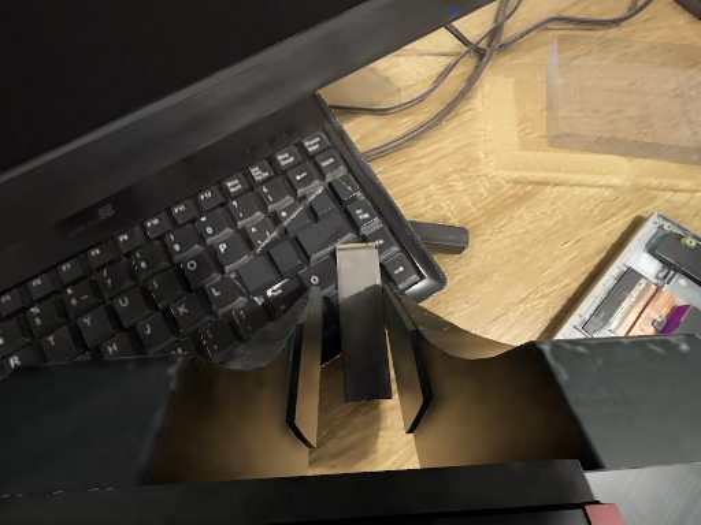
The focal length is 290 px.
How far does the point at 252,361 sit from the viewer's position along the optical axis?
0.067 m

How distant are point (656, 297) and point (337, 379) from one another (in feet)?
0.601

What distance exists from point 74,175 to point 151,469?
0.089 m

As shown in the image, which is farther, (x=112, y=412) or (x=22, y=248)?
(x=22, y=248)

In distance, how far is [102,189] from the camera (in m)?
0.086

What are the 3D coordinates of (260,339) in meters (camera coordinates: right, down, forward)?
(-0.026, 0.022, 0.085)

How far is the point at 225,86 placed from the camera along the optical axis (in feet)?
0.276

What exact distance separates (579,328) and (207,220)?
0.696ft

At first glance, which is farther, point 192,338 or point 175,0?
point 192,338

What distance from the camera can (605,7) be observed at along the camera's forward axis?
251mm

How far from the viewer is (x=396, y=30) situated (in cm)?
9.9

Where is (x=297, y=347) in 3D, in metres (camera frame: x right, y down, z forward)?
(-0.016, 0.026, 0.089)

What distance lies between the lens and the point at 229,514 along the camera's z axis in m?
0.024

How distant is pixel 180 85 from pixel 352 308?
111 mm

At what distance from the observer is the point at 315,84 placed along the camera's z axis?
97 mm

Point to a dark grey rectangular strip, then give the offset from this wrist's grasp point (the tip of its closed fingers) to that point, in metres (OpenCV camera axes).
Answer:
(373,347), offset (0.011, 0.033, 0.004)

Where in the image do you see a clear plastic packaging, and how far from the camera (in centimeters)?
[582, 99], 22.0 centimeters

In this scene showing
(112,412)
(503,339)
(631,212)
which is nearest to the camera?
(112,412)

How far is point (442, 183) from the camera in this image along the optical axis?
0.204 m
